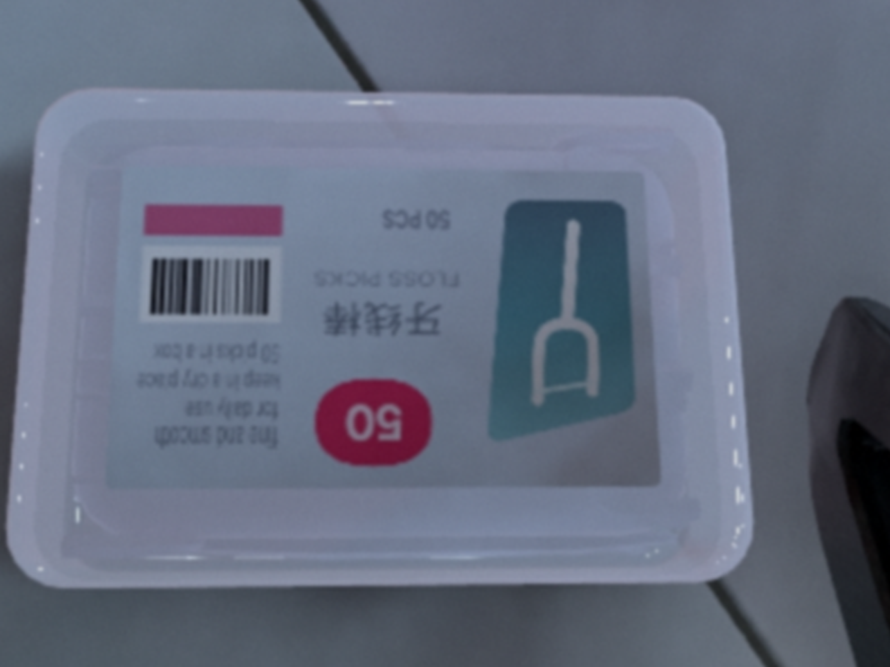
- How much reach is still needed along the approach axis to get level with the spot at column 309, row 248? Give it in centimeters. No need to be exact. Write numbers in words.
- two centimetres
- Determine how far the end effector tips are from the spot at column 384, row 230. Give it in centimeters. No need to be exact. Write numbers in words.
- two centimetres
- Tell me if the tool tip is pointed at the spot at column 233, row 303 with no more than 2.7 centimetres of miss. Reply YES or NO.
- YES
